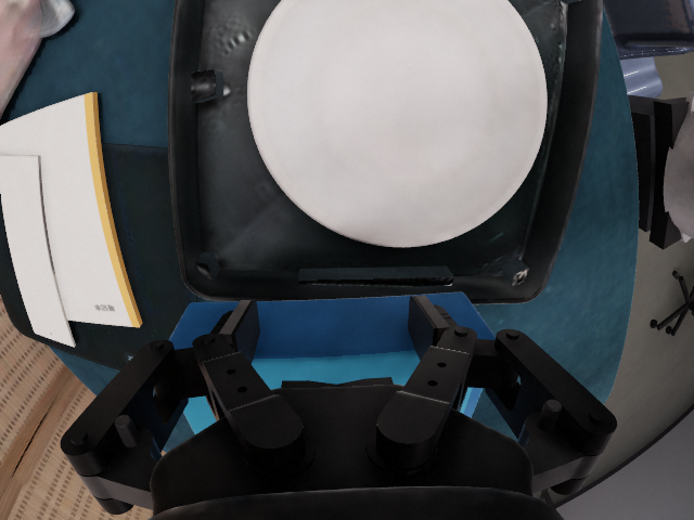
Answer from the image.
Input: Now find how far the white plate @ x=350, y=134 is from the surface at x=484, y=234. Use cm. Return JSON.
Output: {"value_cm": 13.4}
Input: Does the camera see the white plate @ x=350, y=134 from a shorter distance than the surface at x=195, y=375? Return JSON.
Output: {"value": false}
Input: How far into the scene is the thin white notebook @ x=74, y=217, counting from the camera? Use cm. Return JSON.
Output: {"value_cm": 20.6}
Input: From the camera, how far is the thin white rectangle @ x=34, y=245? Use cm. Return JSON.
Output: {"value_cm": 20.7}
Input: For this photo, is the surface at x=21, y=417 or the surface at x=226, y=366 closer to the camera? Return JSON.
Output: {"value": "surface at x=226, y=366"}
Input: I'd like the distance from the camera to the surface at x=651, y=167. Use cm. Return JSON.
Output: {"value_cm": 23.5}
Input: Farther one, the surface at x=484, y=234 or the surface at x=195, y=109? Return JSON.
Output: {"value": "surface at x=484, y=234"}
